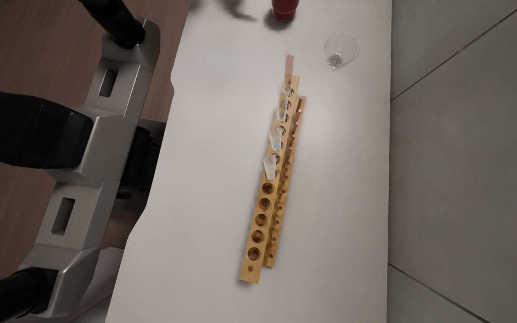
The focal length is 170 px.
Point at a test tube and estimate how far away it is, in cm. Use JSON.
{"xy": [289, 78], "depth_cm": 29.6}
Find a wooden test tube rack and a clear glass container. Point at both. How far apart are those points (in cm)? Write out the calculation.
Wooden test tube rack: at (267, 245), depth ≈ 36.2 cm
Clear glass container: at (340, 56), depth ≈ 44.7 cm
Offset in the image plane ≈ 51.0 cm
Depth offset = 44.7 − 36.2 = 8.5 cm
Distance = √(offset in the image plane² + depth offset²) = √(51.0² + 8.5²) = 51.7 cm
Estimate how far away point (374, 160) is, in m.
0.397
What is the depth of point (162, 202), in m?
0.402
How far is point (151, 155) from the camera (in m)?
1.008
